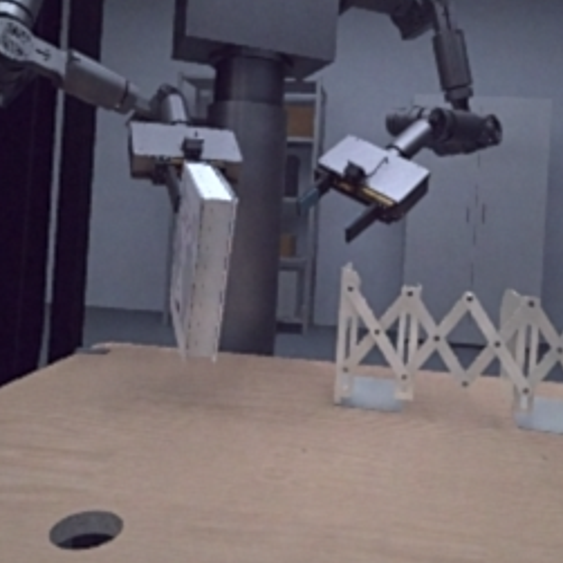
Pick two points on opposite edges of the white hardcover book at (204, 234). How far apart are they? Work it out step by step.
True span ≈ 24.1 cm
Opposite edges: (193, 356), (212, 163)
Span in the image = √((212 − 193)² + (356 − 163)²) = 194 px
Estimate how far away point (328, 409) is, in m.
0.669
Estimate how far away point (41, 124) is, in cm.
220.7
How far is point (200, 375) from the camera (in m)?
0.775
